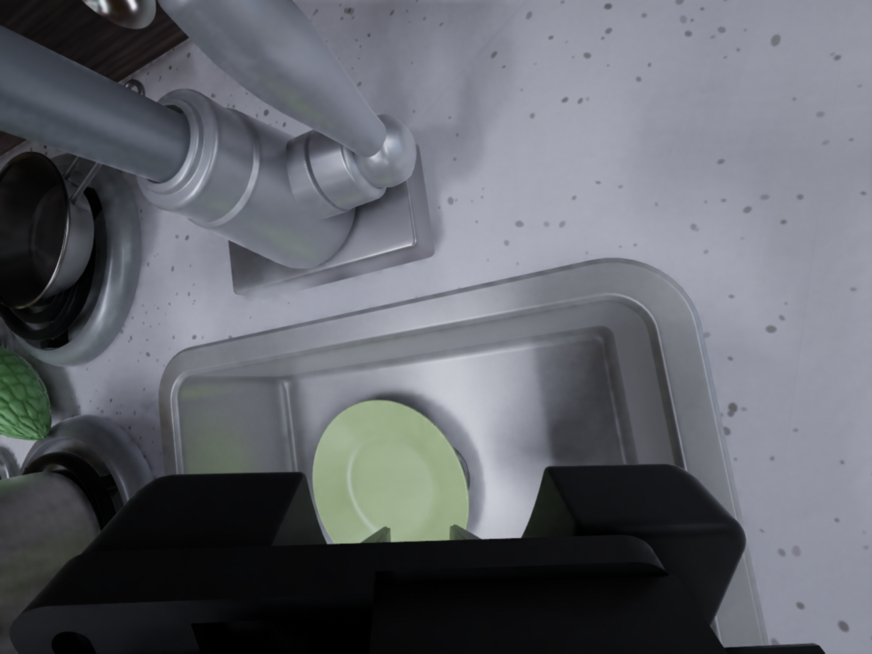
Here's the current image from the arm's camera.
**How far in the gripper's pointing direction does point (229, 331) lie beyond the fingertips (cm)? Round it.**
7

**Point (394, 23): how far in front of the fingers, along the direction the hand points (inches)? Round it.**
3

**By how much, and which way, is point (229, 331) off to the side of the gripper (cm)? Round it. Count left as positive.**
9

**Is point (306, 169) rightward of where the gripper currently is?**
nope

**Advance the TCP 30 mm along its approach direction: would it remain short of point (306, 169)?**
nope

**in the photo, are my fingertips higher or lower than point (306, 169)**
lower

